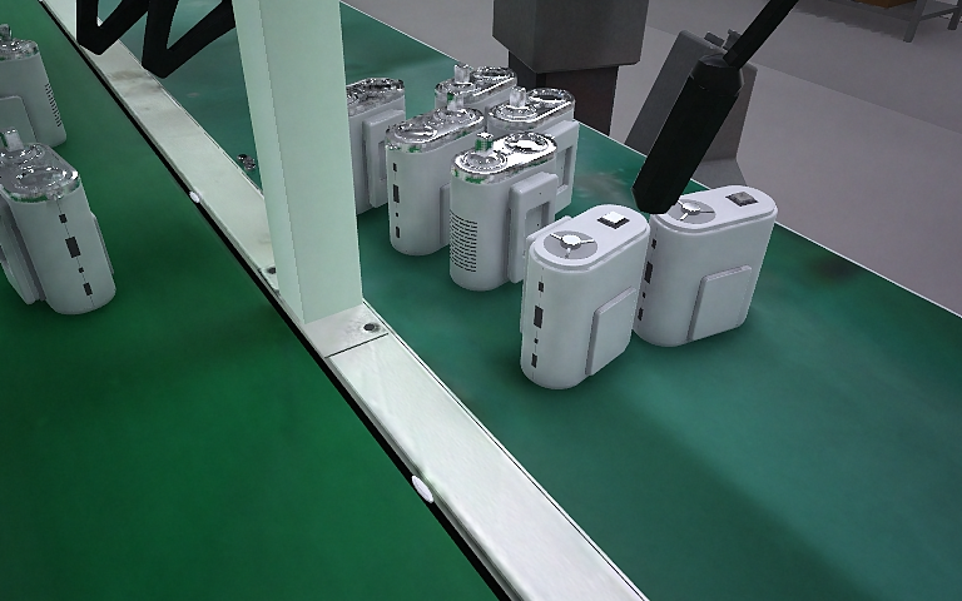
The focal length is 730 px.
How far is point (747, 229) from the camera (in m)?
0.380
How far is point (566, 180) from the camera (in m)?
0.516
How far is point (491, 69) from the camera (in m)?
0.547
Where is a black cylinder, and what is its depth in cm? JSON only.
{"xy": [651, 187], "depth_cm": 17.0}
